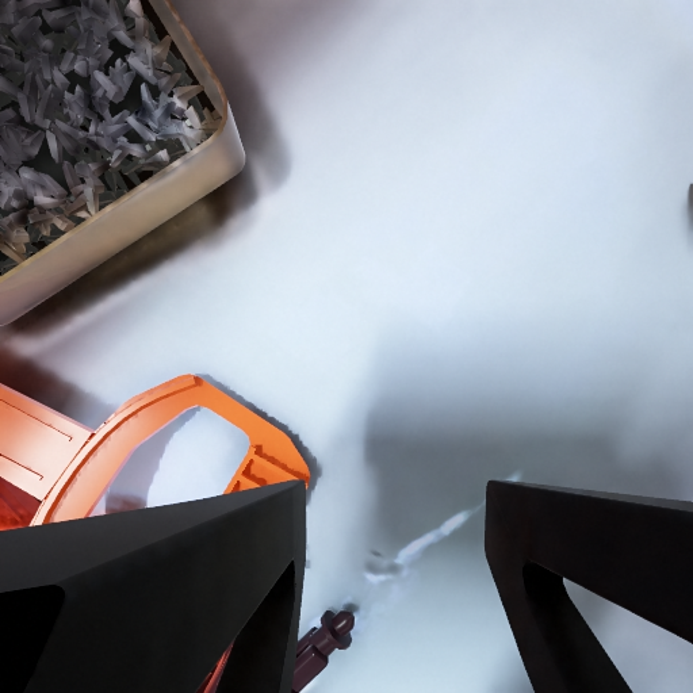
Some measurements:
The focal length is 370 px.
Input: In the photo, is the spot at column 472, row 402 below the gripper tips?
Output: No.
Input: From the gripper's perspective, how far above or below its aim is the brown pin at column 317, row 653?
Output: Offset is 6.2 cm down.
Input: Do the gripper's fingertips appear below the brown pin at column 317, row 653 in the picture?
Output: No.
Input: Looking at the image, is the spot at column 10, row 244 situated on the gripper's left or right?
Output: Hmm, left.
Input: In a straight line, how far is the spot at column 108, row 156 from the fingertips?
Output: About 9.6 cm straight-line.
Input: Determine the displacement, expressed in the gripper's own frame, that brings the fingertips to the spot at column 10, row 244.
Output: Move 8.1 cm left, 5.2 cm up and 1.6 cm forward.
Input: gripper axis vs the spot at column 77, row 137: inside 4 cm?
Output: No.
